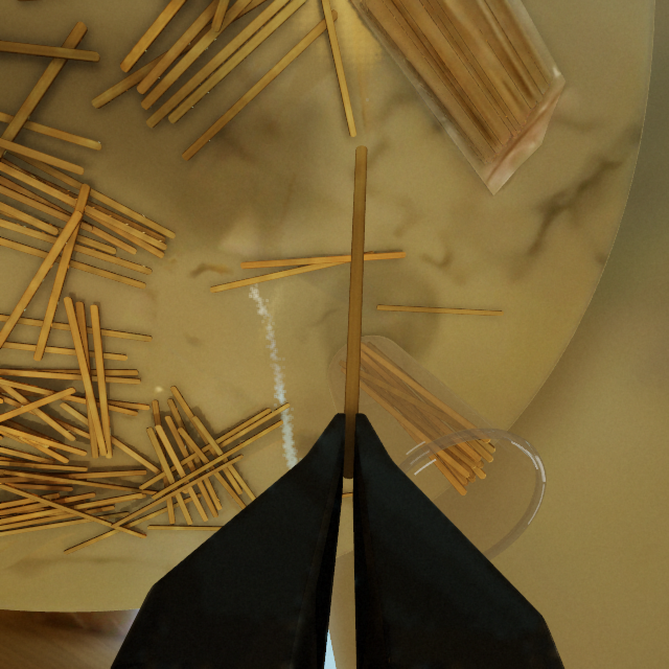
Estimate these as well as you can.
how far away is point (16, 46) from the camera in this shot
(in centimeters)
18.2 cm

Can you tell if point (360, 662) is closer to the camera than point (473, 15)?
yes

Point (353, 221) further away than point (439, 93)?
no

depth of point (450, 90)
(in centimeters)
23.7 cm

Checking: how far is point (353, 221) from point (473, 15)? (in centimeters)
20.2 cm

